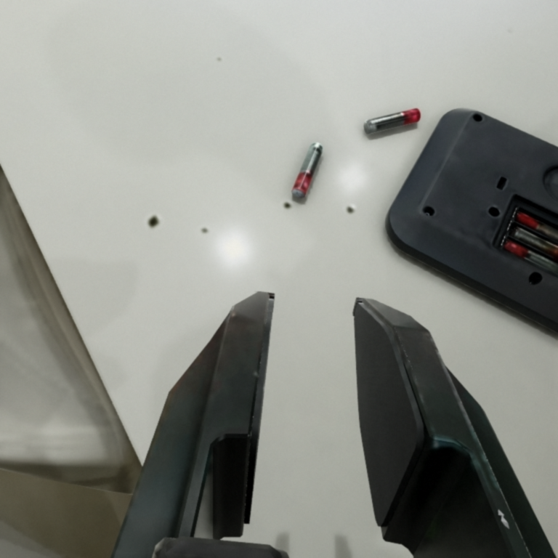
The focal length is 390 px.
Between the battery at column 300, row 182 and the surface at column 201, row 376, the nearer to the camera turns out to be the surface at column 201, row 376.
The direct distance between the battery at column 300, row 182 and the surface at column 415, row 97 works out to 5.3 inches.
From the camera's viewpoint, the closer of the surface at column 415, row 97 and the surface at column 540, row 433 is the surface at column 540, row 433.
